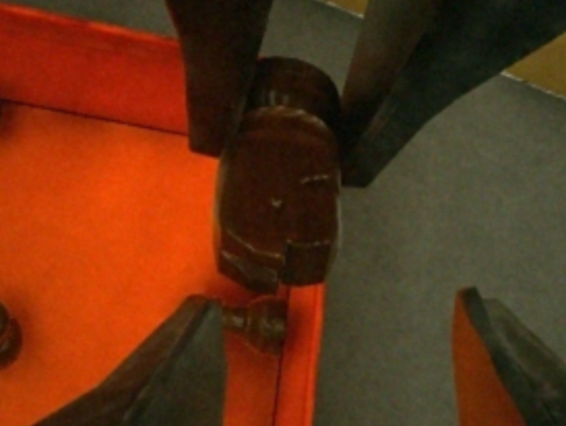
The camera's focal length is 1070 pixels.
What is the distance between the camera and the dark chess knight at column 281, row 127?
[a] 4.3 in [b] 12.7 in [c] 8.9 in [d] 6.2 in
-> d
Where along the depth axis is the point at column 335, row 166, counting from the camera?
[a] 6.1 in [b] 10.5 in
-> a
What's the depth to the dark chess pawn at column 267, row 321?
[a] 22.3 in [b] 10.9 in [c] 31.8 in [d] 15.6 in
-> b
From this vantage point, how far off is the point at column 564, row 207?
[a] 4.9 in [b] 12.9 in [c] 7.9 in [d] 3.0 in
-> b
